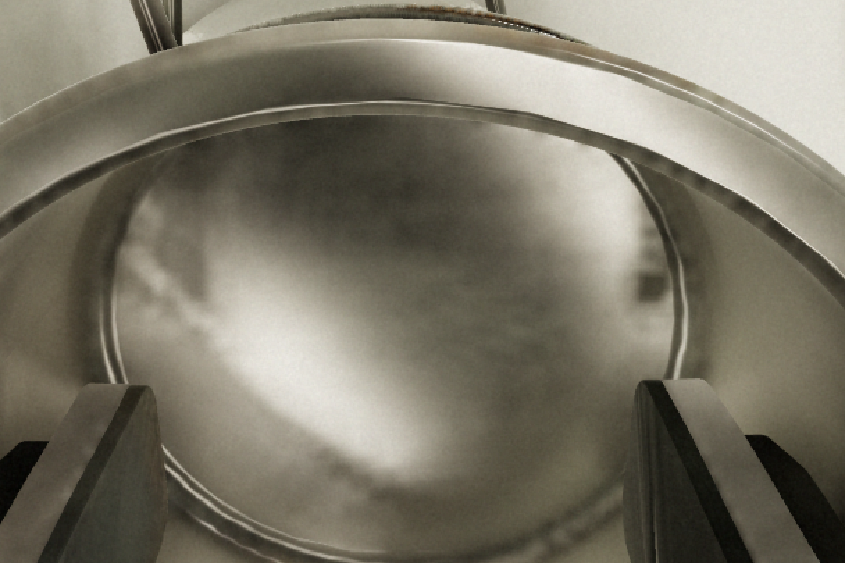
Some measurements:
sideways move to the steel pot at (307, 3): Left by 1.1 centimeters.
the steel pot at (307, 3) vertical offset from gripper line, end-effector frame: Up by 4.4 centimeters.
jaw tips to the steel pot at (307, 3) forward along the approach axis: 2.6 centimeters.
